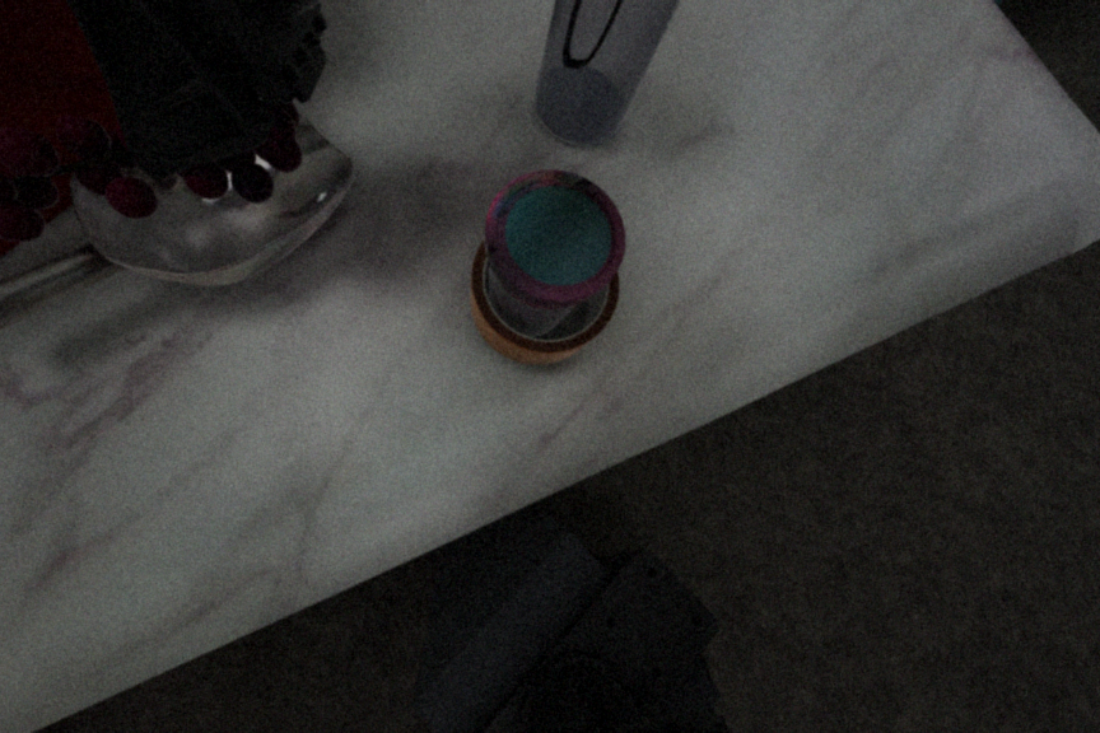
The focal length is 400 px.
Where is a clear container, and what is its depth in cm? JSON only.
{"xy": [616, 42], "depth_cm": 24.2}
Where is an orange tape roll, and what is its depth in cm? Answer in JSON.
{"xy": [495, 336], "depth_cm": 25.6}
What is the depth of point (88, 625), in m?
0.236
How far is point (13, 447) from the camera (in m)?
0.249
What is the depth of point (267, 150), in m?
0.215
